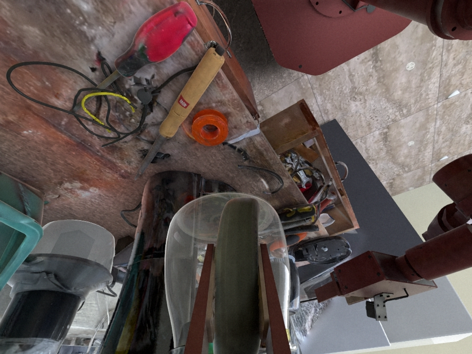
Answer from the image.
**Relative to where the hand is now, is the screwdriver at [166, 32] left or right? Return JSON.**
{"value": "left"}

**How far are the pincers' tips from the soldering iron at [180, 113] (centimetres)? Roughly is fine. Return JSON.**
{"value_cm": 21}

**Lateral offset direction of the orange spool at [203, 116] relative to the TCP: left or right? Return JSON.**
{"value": "left"}

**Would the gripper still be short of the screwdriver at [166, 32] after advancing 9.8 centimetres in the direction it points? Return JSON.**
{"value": true}

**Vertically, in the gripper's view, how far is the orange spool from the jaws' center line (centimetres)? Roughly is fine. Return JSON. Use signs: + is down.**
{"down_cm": -3}

